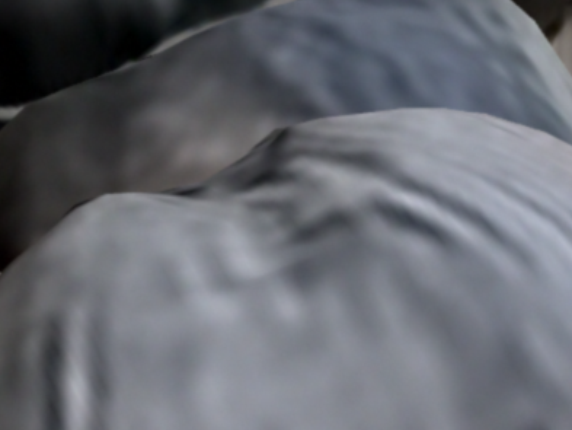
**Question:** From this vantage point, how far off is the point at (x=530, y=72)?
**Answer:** 44.4 cm

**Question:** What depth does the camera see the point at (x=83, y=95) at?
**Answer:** 44.0 cm

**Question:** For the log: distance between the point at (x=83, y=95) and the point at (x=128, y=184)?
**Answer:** 2.2 cm

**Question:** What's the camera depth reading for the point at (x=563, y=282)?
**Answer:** 31.6 cm

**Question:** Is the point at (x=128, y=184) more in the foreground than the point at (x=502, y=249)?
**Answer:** No

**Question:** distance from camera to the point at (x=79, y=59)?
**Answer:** 48.2 cm

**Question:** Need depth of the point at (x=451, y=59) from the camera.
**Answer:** 43.3 cm

